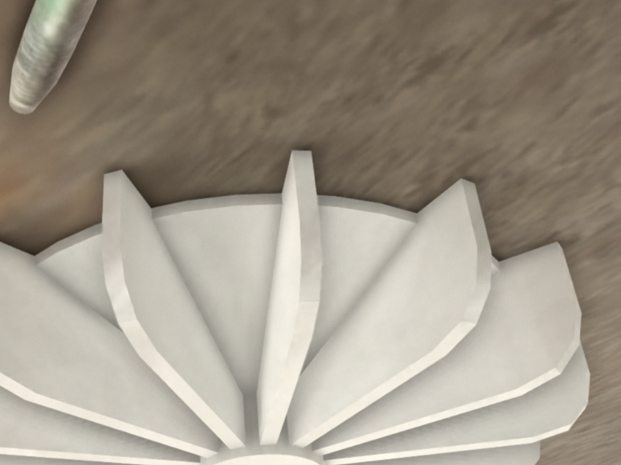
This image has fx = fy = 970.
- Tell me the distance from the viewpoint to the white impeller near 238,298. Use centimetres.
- 13.5 cm
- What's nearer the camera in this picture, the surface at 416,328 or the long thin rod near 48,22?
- The long thin rod near 48,22
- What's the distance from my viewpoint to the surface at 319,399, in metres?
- 0.141 m
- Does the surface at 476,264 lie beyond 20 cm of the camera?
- No
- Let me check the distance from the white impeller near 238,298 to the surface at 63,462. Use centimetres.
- 4.3 cm
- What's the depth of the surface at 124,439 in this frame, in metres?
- 0.144 m
